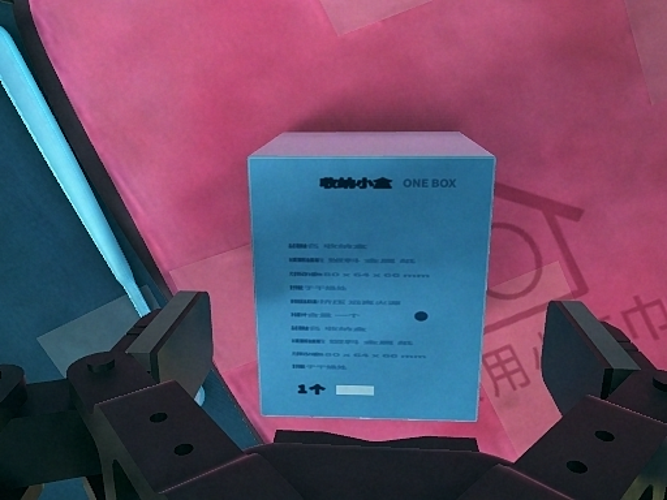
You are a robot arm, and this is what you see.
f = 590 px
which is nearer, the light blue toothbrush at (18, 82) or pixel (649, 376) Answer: Pixel (649, 376), it seems.
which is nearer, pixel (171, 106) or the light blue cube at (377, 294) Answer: The light blue cube at (377, 294), it seems.
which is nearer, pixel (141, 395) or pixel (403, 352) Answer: Pixel (141, 395), it seems.
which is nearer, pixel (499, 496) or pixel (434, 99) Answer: Pixel (499, 496), it seems.
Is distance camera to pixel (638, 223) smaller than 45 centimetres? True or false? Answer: true
